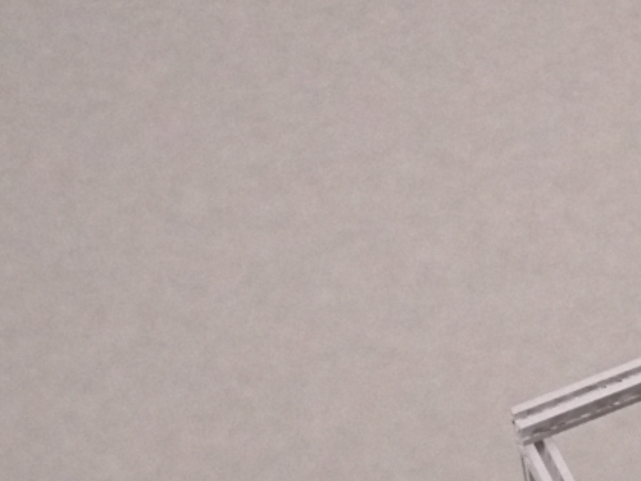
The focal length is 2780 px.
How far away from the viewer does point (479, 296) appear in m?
2.746

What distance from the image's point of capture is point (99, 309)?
9.232ft

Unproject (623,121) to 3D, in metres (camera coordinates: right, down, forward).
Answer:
(0.314, -0.124, 2.873)

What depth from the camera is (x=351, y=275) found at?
279.1 cm

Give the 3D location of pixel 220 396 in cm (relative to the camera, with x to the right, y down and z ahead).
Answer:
(-9.6, 15.1, 271.5)

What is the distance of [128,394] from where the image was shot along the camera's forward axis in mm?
2734

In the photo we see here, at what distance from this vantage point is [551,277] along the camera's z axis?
9.018 feet

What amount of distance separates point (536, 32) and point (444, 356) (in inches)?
17.69

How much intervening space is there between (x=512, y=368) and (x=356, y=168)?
1.059 feet

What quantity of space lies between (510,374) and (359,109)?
40.6 centimetres

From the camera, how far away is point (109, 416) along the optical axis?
2.720 meters

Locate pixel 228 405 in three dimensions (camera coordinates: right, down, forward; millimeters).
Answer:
(-89, 159, 2706)

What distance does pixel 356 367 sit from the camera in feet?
8.897

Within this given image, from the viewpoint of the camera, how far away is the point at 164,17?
308.4 centimetres

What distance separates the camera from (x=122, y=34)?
3076 mm
